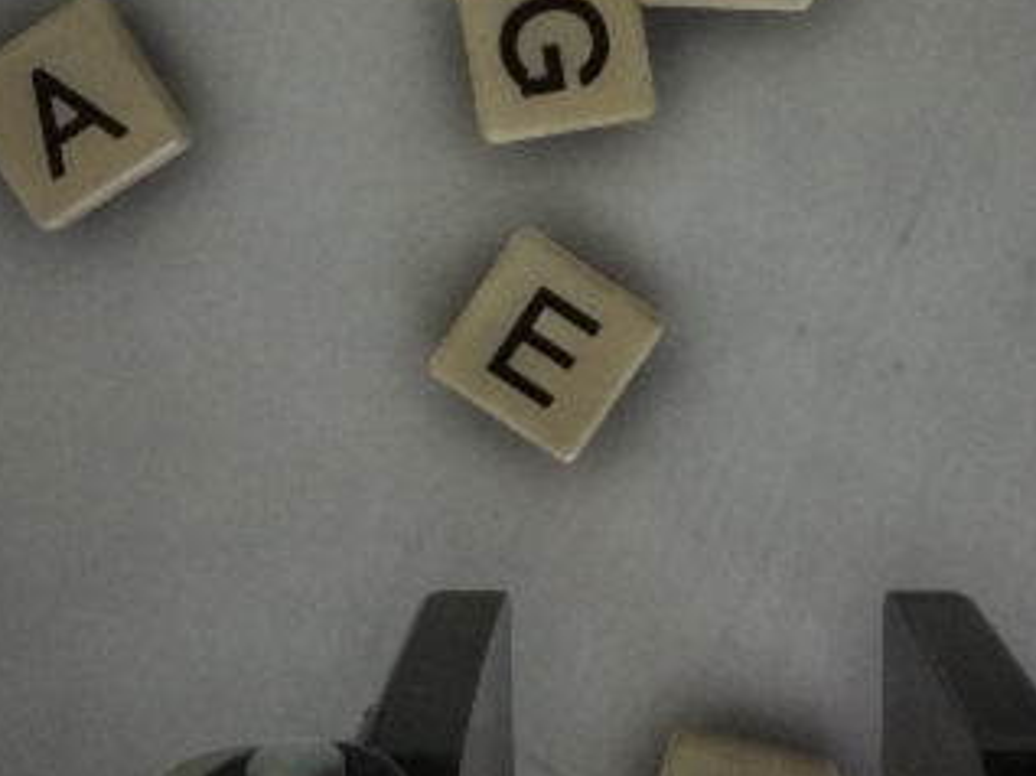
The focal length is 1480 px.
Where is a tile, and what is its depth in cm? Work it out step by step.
Location: (102, 119)
Opposite edges: (22, 36), (121, 188)
Apparent span = √((121 - 22)² + (188 - 36)²) = 181 px
True span ≈ 1.9 cm
Distance from the camera = focal length · true span / apparent span = 1480 · 1.9 / 181 = 15.5 cm
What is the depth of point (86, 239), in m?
0.165
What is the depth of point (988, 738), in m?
0.089
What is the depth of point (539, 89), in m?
0.158
